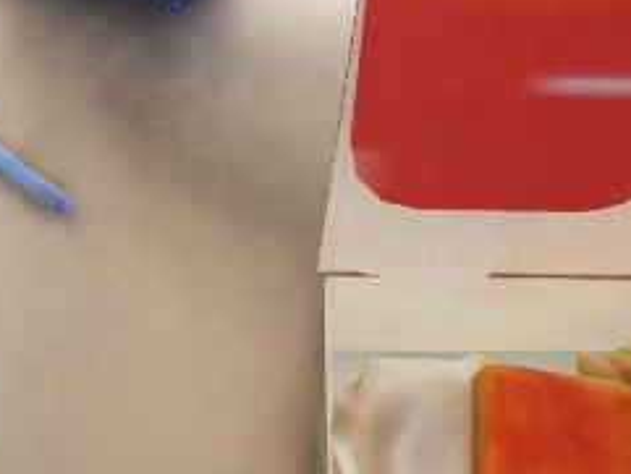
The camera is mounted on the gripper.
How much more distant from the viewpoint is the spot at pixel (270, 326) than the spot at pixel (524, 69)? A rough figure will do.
12cm.
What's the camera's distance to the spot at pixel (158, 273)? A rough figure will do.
20cm.
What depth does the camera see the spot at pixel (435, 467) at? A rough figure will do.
14cm.
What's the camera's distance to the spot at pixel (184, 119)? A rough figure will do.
25cm.
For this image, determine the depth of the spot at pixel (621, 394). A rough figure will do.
14cm.
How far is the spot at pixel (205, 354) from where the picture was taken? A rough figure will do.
19cm.
